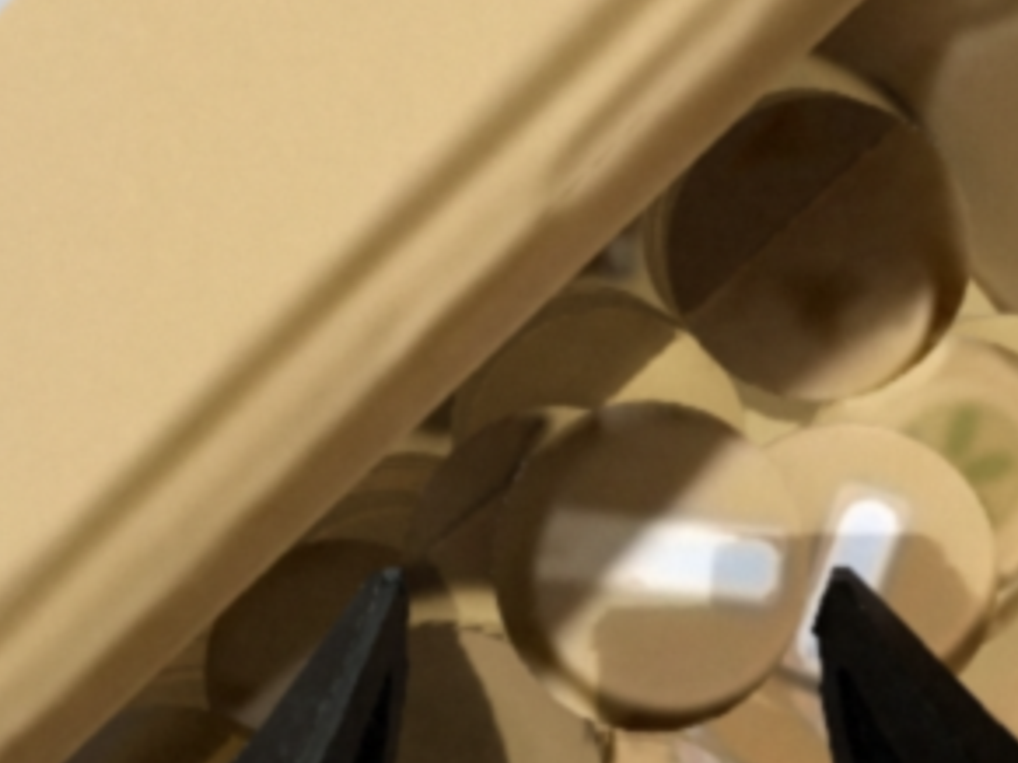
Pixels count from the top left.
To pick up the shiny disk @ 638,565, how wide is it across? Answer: approximately 5.4 cm
